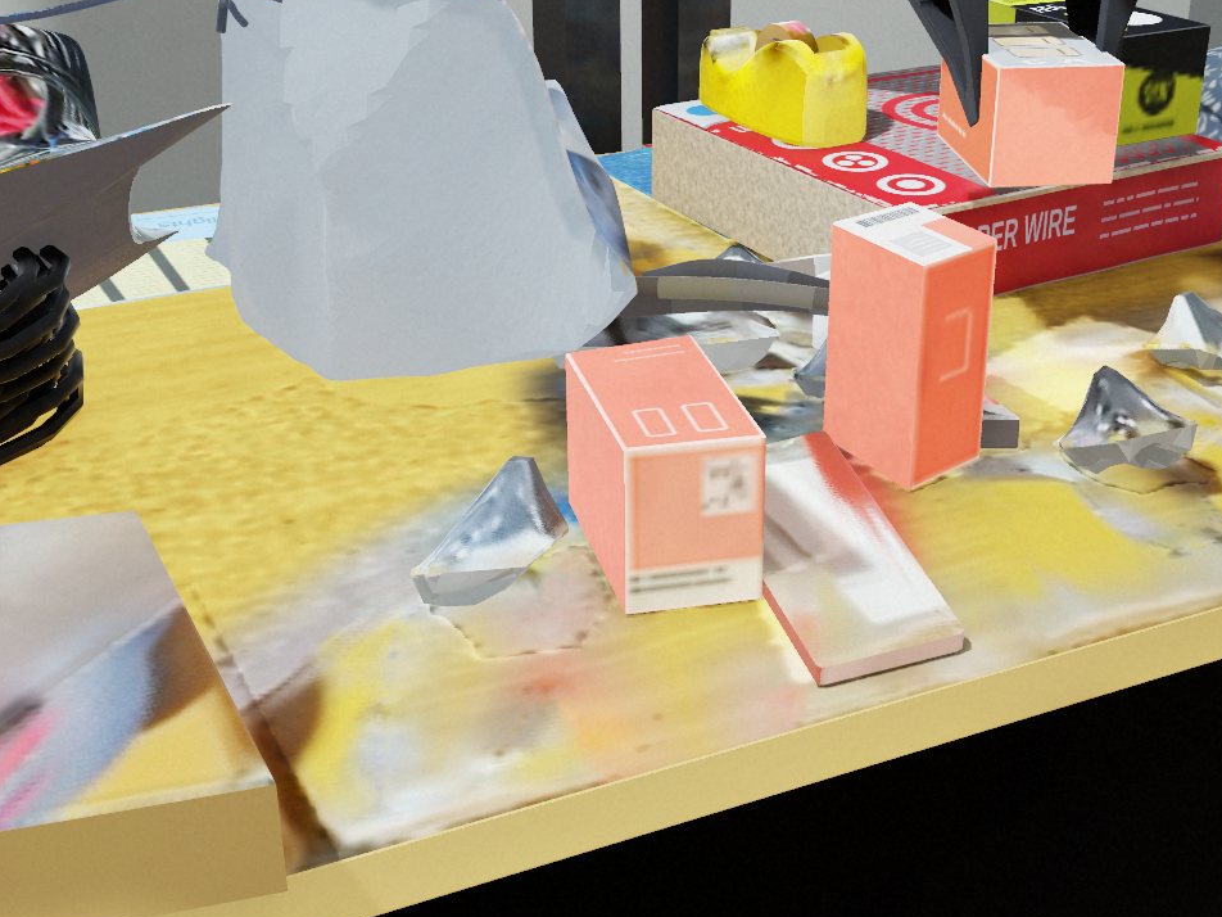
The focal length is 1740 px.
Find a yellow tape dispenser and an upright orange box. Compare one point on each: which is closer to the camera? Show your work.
Yellow tape dispenser: pixel (781, 87), depth: about 88.2 cm
Upright orange box: pixel (923, 352), depth: about 63.5 cm
Depths: 63.5 < 88.2
Answer: upright orange box
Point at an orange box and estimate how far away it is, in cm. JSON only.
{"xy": [643, 484], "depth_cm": 55.4}
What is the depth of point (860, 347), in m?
0.66
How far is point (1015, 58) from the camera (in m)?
0.71
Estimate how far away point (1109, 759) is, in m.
0.61
